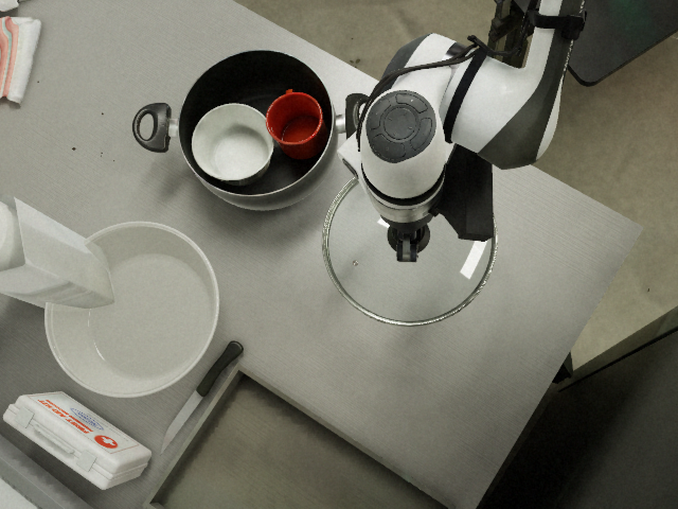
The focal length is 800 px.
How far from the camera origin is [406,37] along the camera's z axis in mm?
2383

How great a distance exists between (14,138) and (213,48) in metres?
0.375

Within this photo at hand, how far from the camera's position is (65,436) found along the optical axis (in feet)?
3.642

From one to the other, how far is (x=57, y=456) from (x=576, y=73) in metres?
0.960

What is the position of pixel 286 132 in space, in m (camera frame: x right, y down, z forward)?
(-0.087, -0.202, 1.317)

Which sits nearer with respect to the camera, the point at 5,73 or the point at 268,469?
the point at 268,469

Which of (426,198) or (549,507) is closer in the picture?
(426,198)

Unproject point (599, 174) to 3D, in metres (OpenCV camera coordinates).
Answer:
(0.726, -0.223, 2.214)

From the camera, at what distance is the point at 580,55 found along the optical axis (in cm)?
125.3

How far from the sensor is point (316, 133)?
4.022 ft

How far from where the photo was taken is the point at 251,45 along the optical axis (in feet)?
4.501

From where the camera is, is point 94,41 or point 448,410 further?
point 94,41

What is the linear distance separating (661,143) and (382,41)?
0.854m

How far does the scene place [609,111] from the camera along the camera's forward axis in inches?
88.89

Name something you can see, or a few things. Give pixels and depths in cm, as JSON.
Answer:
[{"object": "white plastic bowl", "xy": [172, 340], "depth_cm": 125.2}, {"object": "red cup", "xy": [303, 125], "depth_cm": 131.6}, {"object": "white box", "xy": [113, 459], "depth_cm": 109.7}]

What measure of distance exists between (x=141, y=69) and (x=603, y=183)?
4.470ft

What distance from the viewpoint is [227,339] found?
124.4cm

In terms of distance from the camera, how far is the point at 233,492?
1.178 m
